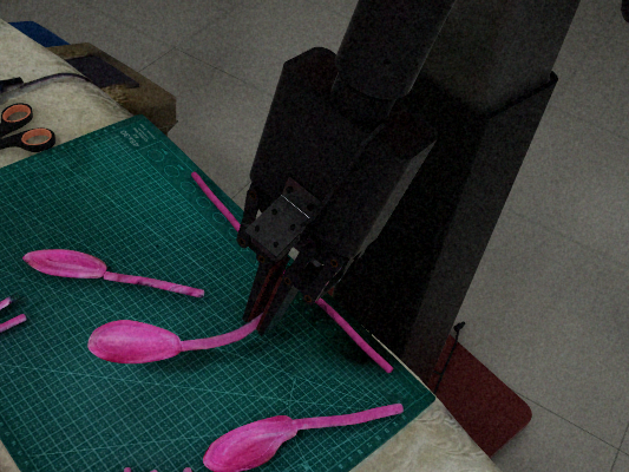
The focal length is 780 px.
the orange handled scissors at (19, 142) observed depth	79.4 cm
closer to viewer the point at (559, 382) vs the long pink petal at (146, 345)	the long pink petal at (146, 345)
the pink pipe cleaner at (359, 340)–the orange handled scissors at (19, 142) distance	40.5 cm
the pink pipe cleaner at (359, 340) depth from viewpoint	67.7 cm
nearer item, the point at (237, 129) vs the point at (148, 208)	the point at (148, 208)
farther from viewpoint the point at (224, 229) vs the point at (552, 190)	the point at (552, 190)
